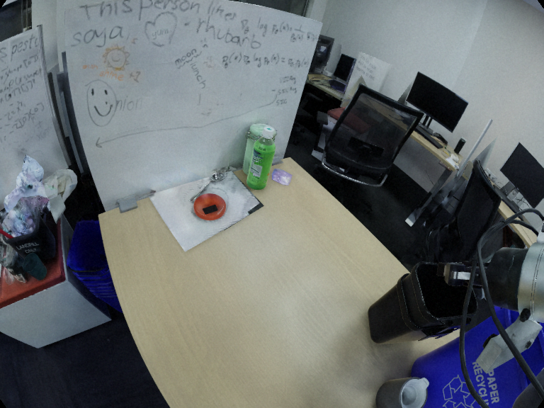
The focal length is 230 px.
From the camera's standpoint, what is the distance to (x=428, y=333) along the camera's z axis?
32.3 cm

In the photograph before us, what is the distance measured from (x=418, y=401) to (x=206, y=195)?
2.490ft

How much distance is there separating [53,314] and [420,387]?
49.61 inches

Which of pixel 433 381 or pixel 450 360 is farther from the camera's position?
pixel 433 381

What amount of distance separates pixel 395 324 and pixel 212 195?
0.568m

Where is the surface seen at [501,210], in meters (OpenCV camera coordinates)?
(1.934, 0.051, 1.251)

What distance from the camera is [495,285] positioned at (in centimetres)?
16.1

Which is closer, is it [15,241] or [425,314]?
[425,314]

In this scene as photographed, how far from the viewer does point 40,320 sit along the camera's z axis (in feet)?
1.730

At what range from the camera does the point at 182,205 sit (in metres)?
0.626

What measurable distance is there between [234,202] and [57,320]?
98.8cm

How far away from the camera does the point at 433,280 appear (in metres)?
0.424

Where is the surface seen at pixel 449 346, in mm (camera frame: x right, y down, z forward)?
(382, 306, 325)

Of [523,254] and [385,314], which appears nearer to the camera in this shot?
[523,254]

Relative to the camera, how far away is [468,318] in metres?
0.293

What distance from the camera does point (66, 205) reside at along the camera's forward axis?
119.5 centimetres

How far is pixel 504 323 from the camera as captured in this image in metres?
0.206
